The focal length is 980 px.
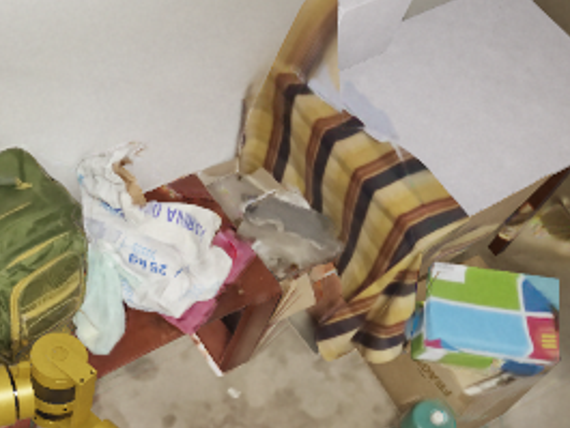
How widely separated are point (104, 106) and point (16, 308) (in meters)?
0.521

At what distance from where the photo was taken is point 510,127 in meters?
2.586

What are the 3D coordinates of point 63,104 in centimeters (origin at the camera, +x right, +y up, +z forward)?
(-46.2, 22.9, 203.3)

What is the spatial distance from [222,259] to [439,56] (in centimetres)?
81.5

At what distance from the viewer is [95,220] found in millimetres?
2221

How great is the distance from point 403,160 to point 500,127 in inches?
12.58

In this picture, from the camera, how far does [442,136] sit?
8.223ft

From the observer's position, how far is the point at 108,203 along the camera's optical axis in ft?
7.425

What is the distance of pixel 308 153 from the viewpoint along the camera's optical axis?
2.528 metres

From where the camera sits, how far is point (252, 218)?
2.578m

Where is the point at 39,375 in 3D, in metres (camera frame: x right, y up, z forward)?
(-0.392, -0.257, 1.519)

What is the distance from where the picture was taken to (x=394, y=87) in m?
2.565

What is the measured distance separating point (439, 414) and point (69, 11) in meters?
1.348

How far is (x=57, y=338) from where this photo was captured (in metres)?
1.566

